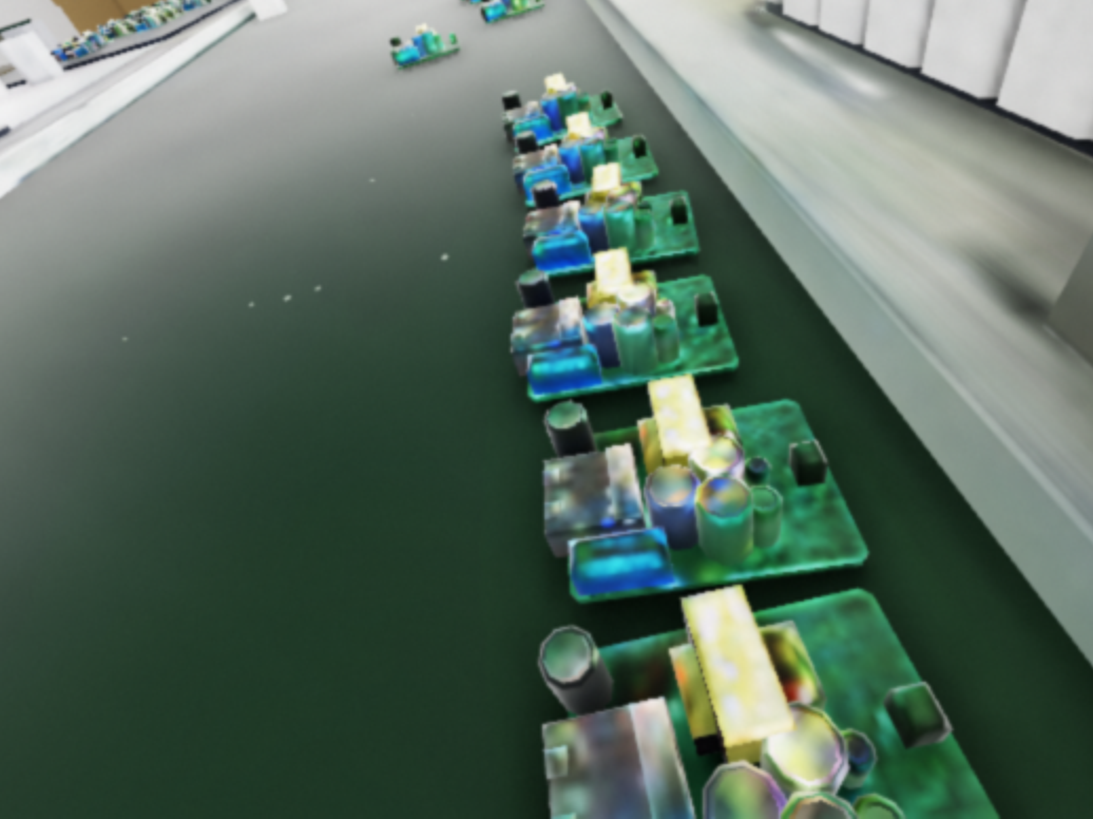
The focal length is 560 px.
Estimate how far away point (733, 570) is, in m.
0.079
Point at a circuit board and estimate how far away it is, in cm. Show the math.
Pixel: (648, 494)
Endpoints: (544, 501), (826, 463)
Apparent span = √((826 - 544)² + (501 - 463)²) = 285 px
True span ≈ 4.2 cm
Distance from the camera = focal length × true span / apparent span = 560 × 4.2 / 285 = 8.3 cm
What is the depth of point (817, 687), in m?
0.061
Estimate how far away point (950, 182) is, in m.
0.110
